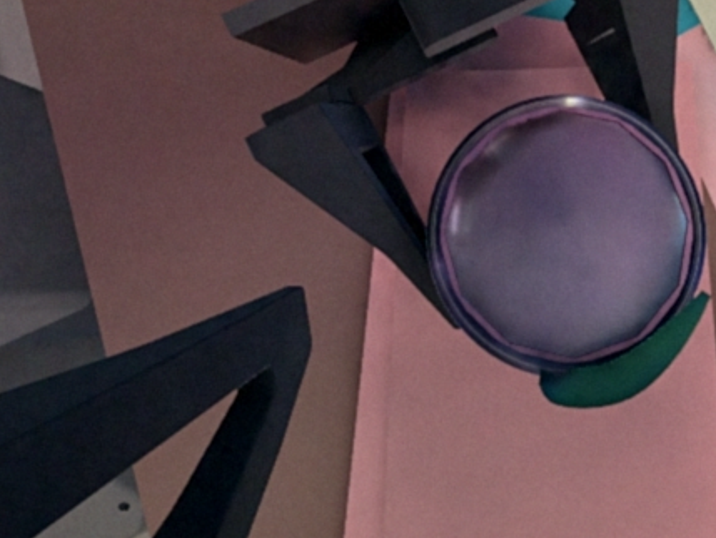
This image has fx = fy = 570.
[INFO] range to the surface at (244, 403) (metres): 0.108
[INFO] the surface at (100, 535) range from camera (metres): 0.735
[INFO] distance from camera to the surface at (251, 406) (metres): 0.107
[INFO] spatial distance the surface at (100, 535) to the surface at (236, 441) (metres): 0.695
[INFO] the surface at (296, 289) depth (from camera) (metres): 0.112
